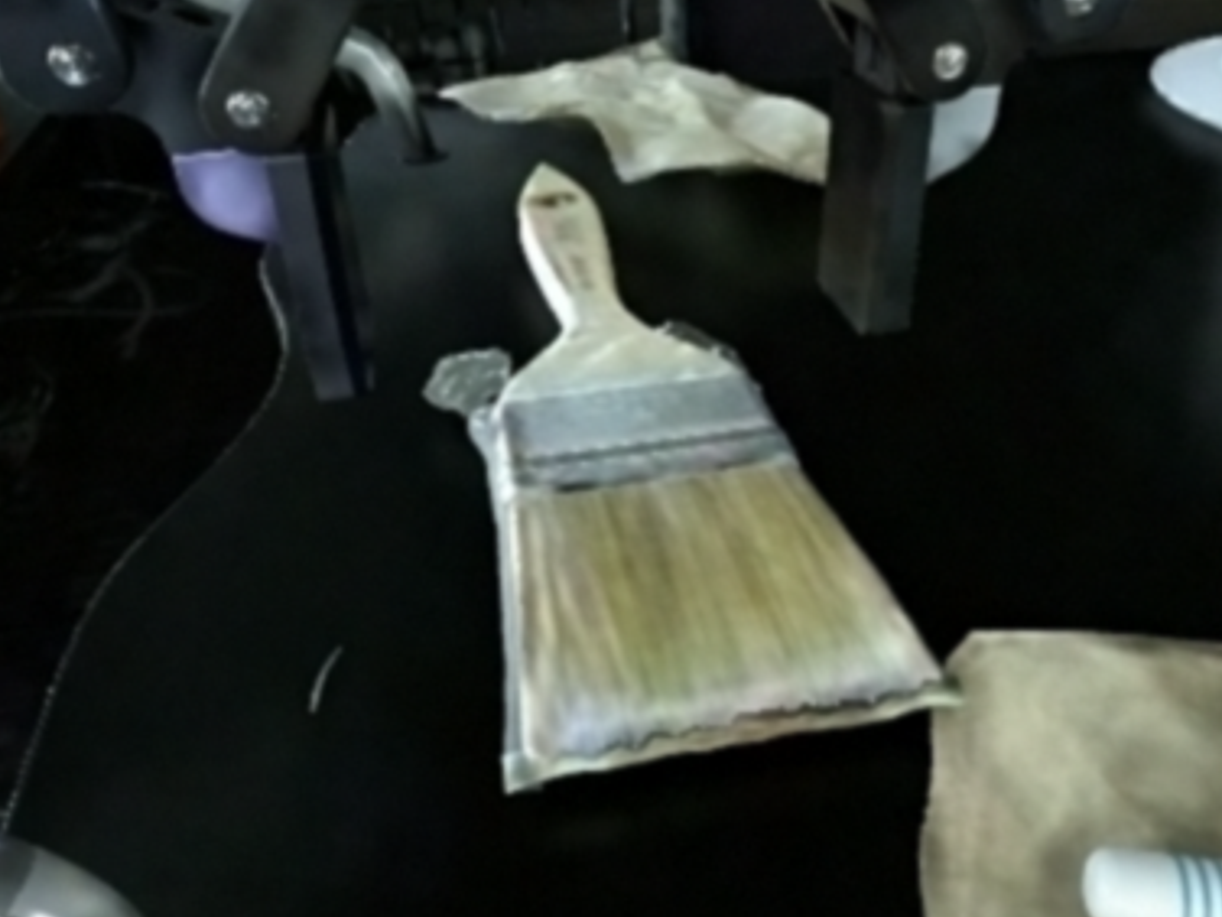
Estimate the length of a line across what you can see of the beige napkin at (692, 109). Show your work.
Actual span: about 12.8 cm
Endpoints: (465, 106), (821, 111)
Span in pixels = sqrt((821 - 465)^2 + (111 - 106)^2) = 356 px
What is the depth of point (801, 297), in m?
0.256
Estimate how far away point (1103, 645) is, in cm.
15.0
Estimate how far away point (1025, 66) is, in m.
0.431
